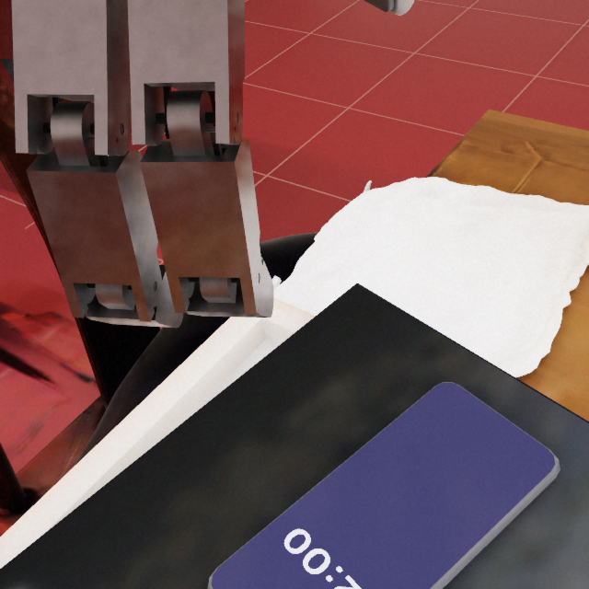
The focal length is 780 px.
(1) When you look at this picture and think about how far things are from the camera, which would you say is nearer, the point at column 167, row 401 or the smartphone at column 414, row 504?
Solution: smartphone at column 414, row 504
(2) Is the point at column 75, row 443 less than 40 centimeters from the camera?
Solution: Nope
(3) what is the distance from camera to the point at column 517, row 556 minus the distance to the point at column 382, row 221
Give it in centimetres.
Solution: -24.5
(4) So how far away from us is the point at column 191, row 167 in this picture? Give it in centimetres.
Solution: 19.8
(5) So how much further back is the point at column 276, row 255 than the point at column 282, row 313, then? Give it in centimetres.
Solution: 36.1
